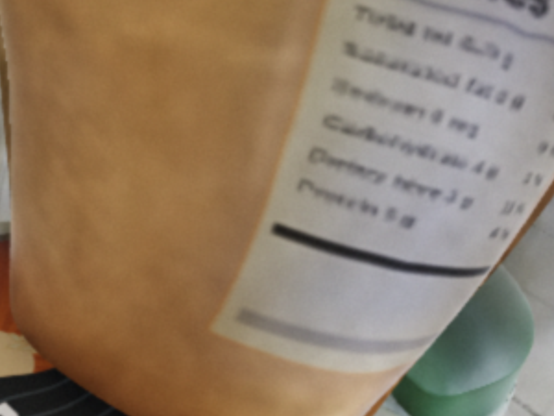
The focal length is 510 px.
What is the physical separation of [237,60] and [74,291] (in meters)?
0.056

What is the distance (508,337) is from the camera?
27.3cm

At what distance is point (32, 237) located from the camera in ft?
0.324

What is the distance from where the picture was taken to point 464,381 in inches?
8.77

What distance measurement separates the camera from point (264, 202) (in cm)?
7.3

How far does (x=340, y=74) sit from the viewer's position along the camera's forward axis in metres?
0.064

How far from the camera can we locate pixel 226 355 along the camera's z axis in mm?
83

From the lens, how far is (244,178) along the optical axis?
0.241ft

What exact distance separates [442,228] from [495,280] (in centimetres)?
29.3

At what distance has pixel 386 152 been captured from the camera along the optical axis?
0.216ft

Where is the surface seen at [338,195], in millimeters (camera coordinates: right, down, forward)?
(9, -2, 70)

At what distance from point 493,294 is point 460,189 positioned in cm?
26.8

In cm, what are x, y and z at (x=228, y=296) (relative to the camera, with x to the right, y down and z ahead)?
(-0.7, 1.4, 7.9)

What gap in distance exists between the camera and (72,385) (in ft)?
0.344

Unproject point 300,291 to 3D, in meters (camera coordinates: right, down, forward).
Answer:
(0.004, 0.012, 0.075)

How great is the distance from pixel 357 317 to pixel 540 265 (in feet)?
1.424

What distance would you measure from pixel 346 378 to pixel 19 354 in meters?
0.077
